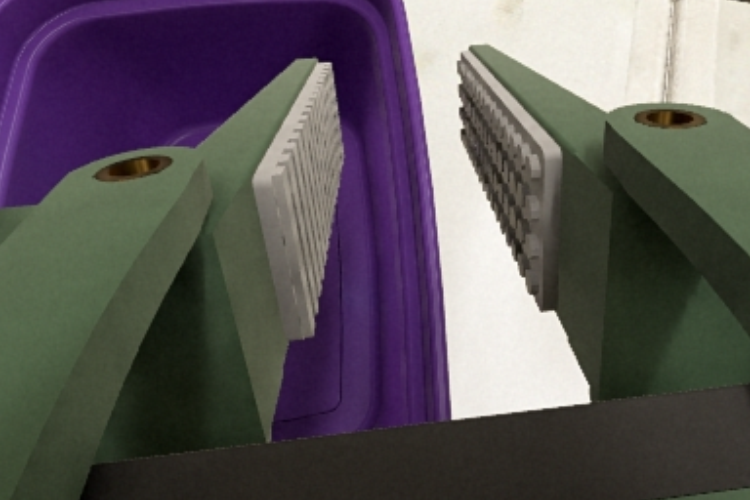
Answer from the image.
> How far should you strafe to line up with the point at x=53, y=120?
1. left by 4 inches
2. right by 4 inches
1
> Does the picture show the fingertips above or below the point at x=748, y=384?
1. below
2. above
2
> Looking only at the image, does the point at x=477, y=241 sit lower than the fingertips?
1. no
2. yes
2
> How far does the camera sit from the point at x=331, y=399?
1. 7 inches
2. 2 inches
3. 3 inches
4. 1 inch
1
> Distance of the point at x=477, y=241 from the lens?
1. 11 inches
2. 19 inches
1
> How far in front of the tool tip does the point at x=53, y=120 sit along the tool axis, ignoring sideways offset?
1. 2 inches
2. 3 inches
1
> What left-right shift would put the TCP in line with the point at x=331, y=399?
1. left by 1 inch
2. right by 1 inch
1
